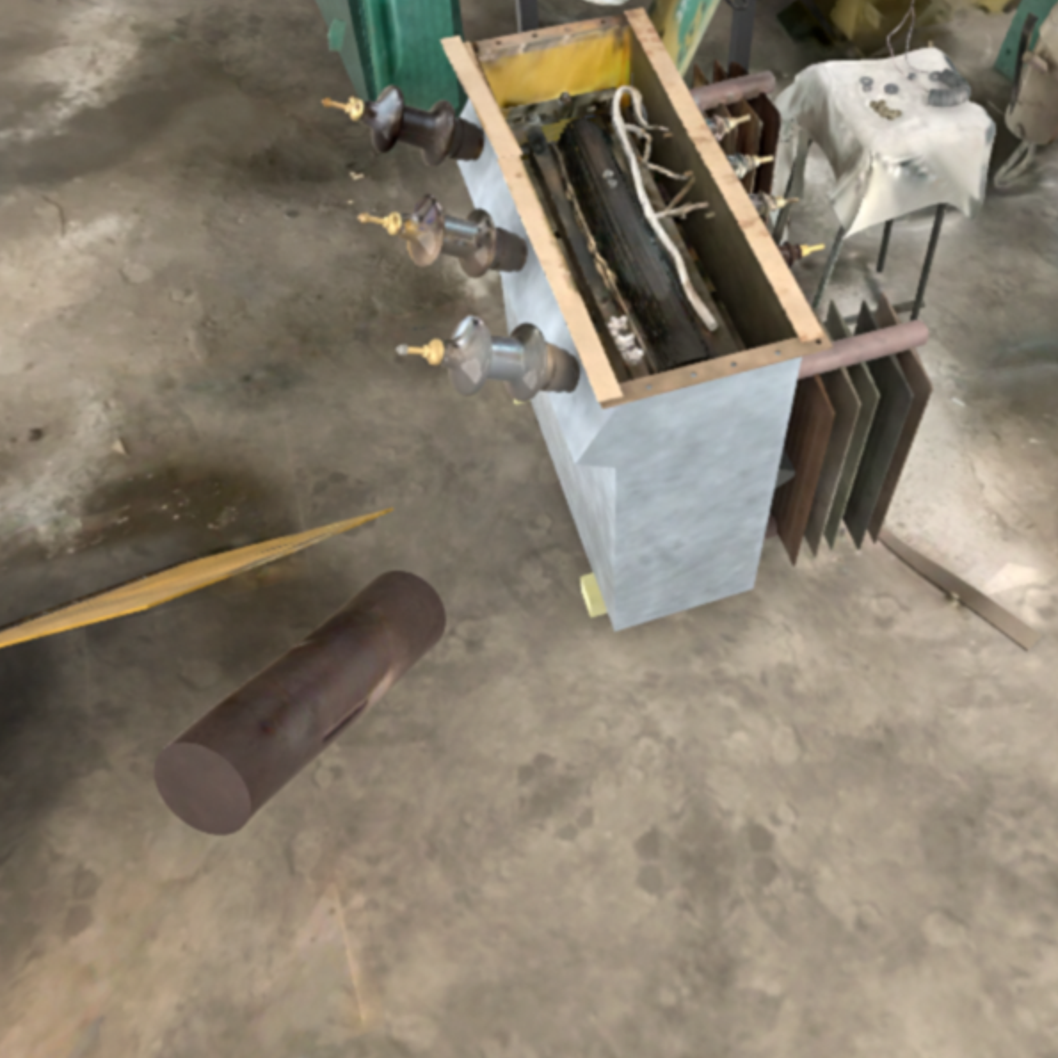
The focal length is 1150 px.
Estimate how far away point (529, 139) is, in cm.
242.9
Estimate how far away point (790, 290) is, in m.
1.969
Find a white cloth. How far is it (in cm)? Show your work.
Position in the image: (886, 189)
Endpoints: (871, 60), (891, 218)
Apparent size = √((891 − 871)² + (218 − 60)²) = 159 px
Real size ≈ 37.6 cm
Depth = focal length × real size ÷ apparent size = 1150 × 37.6 ÷ 159 = 271.9 cm
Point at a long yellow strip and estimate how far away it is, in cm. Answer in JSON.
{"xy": [159, 582], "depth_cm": 228.6}
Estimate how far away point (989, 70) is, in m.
3.943
